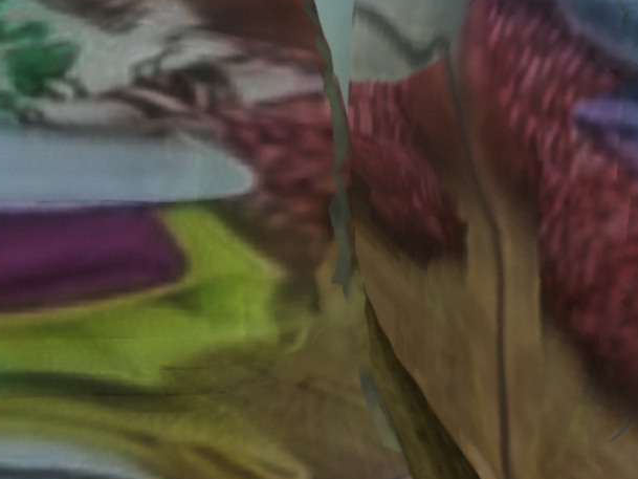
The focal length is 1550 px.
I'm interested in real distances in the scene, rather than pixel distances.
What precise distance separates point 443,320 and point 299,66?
21.8 centimetres

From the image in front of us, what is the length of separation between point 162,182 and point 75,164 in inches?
0.71

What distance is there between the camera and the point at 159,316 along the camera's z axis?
0.315m

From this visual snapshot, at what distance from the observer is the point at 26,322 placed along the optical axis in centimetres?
31.5

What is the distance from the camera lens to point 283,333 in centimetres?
32.3

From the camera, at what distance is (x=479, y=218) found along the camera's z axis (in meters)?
0.491

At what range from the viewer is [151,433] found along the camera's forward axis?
0.336 meters

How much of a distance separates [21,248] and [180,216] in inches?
1.29

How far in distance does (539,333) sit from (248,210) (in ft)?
0.460

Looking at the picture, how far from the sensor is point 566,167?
423 millimetres

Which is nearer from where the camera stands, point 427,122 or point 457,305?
point 457,305

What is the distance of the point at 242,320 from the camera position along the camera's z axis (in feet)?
1.041

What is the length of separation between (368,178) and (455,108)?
0.453ft

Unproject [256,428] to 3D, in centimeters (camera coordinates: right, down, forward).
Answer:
(-1.4, 4.2, 34.2)

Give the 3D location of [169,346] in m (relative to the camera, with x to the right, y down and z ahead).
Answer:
(-0.031, 0.022, 0.319)

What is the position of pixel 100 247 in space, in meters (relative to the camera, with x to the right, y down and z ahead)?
(-0.045, 0.002, 0.317)

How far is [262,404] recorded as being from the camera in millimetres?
339

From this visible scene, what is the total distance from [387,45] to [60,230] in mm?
323

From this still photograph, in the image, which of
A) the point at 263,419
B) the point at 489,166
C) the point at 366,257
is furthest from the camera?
the point at 366,257

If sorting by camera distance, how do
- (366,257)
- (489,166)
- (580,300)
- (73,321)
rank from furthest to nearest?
1. (366,257)
2. (489,166)
3. (580,300)
4. (73,321)

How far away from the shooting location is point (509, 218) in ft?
1.511

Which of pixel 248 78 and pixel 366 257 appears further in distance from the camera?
pixel 366 257

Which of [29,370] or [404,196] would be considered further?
[404,196]
